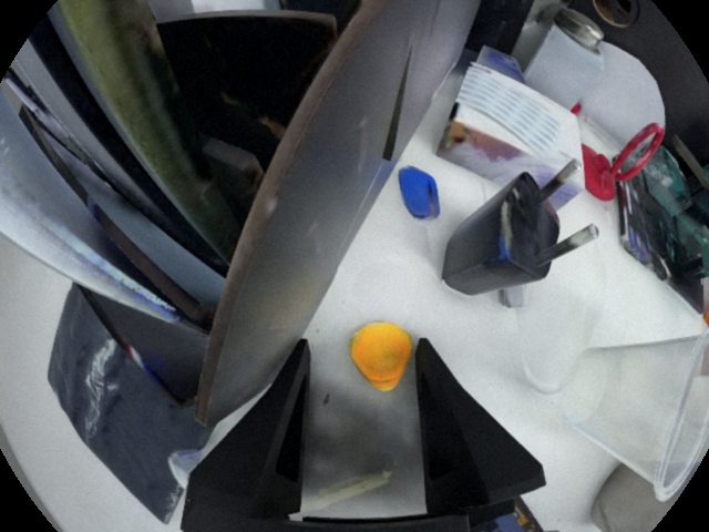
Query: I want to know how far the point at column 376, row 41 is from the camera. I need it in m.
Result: 0.035 meters
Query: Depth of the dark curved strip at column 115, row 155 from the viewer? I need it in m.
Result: 0.025 meters
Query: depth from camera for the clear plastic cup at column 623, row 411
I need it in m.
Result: 0.061 meters
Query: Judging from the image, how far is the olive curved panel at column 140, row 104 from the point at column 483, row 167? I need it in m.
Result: 0.163 meters
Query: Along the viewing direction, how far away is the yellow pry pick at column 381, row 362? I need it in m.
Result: 0.121 meters
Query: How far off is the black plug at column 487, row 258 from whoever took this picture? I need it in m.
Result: 0.087 meters
